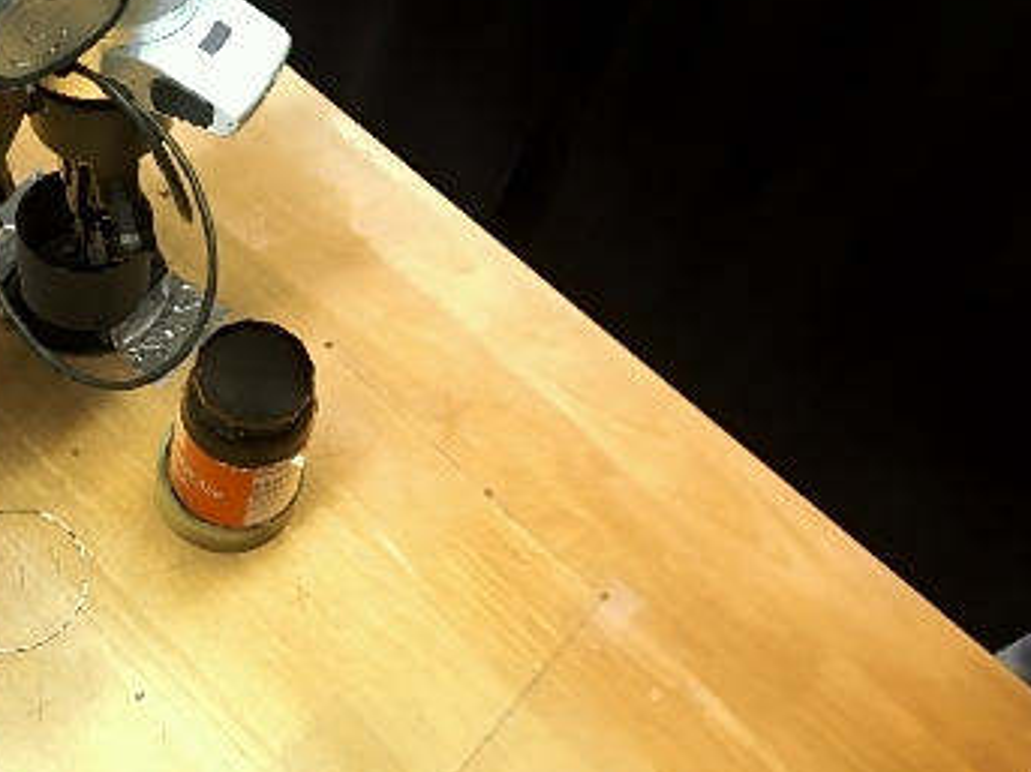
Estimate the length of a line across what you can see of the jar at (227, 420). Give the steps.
Physical size ≈ 7.0 cm
Endpoints: (177, 410), (312, 437)
Size in the image = √((312 - 177)² + (437 - 410)²) = 138 px
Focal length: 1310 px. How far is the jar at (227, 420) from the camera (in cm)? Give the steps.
Distance = focal length × physical size / size in the image = 1310 × 7.0 / 138 = 66.4 cm
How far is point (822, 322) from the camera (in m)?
1.05
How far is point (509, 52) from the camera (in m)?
1.10
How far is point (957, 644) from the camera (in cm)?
76.4
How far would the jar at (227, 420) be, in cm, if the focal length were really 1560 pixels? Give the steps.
Distance = focal length × physical size / size in the image = 1560 × 7.0 / 138 = 79.1 cm
